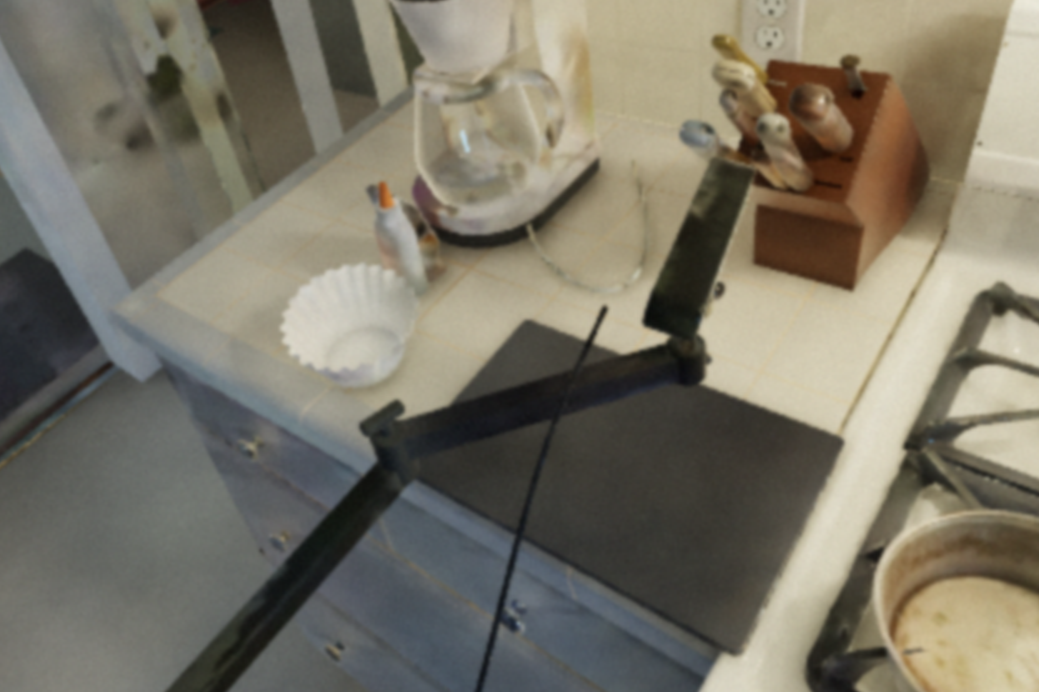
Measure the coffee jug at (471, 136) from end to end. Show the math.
Real size ≈ 17.2 cm
Edges: (414, 148), (564, 118)
Apparent size = sqrt((564 - 414)^2 + (148 - 118)^2) = 153 px
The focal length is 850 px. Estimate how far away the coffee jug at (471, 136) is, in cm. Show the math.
Depth = focal length * real size / apparent size = 850 * 17.2 / 153 = 95.6 cm
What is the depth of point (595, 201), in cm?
103.9
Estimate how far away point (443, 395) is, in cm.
84.1
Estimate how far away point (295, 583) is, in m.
0.574
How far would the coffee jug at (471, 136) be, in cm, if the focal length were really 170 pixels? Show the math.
Depth = focal length * real size / apparent size = 170 * 17.2 / 153 = 19.1 cm
